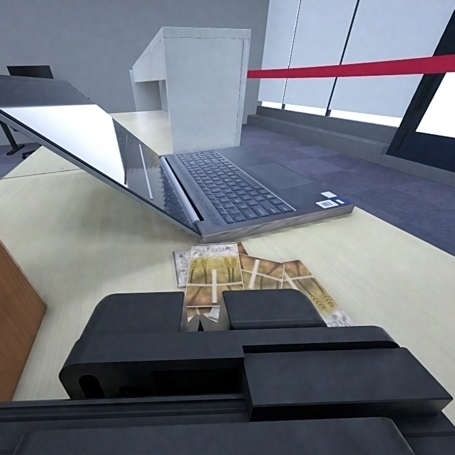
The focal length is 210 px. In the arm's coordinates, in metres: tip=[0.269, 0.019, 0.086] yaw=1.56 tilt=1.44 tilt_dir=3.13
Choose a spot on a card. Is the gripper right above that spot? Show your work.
Card: at (182, 268)
Where the gripper would land: (199, 334)
Error right in the picture: about -0.016 m
Error up in the picture: about 0.074 m
Picture right, in the arm's axes = (cos(yaw), sin(yaw)) = (cos(1.56), sin(1.56)) = (0.011, 1.000)
Picture up, in the arm's axes = (-sin(yaw), cos(yaw)) = (-1.000, 0.011)
Move = error right * picture right + error up * picture up = -0.016 * (0.011, 1.000) + 0.074 * (-1.000, 0.011) = (-0.074, -0.015) m
Goal = tip + move = (0.269, 0.019) + (-0.074, -0.015) = (0.195, 0.004) m
Distance to move = sqrt((-0.074)^2 + (-0.015)^2) = 0.076 m
Lined up (within 0.02 m)? 0.076 >= 0.02, so no
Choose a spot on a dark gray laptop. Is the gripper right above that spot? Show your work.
Dark gray laptop: at (260, 203)
Where the gripper would land: (199, 334)
Error right in the picture: about 0.098 m
Error up in the picture: about 0.184 m
Picture right, in the arm's axes = (cos(yaw), sin(yaw)) = (cos(1.56), sin(1.56)) = (0.011, 1.000)
Picture up, in the arm's axes = (-sin(yaw), cos(yaw)) = (-1.000, 0.011)
Move = error right * picture right + error up * picture up = 0.098 * (0.011, 1.000) + 0.184 * (-1.000, 0.011) = (-0.183, 0.100) m
Goal = tip + move = (0.269, 0.019) + (-0.183, 0.100) = (0.086, 0.119) m
Distance to move = sqrt((-0.183)^2 + 0.100^2) = 0.209 m
Lined up (within 0.02 m)? 0.209 >= 0.02, so no
